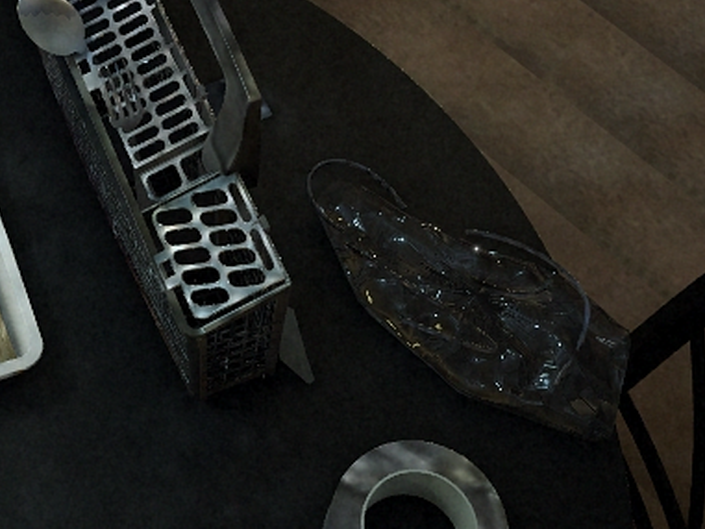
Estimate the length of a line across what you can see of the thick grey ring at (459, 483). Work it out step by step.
Actual span ≈ 10.5 cm
Opposite edges: (339, 484), (491, 484)
Span in pixels = 491 − 339 = 152 px
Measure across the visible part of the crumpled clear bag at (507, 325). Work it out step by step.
Actual span ≈ 24.0 cm
Opposite edges: (329, 239), (623, 382)
Span in pixels = √((623 − 329)² + (382 − 239)²) = 327 px
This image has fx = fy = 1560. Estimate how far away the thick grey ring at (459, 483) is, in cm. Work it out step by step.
Depth = focal length × actual span ÷ span in pixels = 1560 × 10.5 ÷ 152 = 107.8 cm
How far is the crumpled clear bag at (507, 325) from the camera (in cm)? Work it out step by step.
Depth = focal length × actual span ÷ span in pixels = 1560 × 24.0 ÷ 327 = 114.5 cm
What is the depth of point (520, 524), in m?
1.11
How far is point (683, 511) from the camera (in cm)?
186.1
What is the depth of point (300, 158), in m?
1.26
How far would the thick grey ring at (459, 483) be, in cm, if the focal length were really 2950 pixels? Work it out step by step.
Depth = focal length × actual span ÷ span in pixels = 2950 × 10.5 ÷ 152 = 203.8 cm
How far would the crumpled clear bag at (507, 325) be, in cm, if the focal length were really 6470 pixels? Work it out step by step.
Depth = focal length × actual span ÷ span in pixels = 6470 × 24.0 ÷ 327 = 474.9 cm
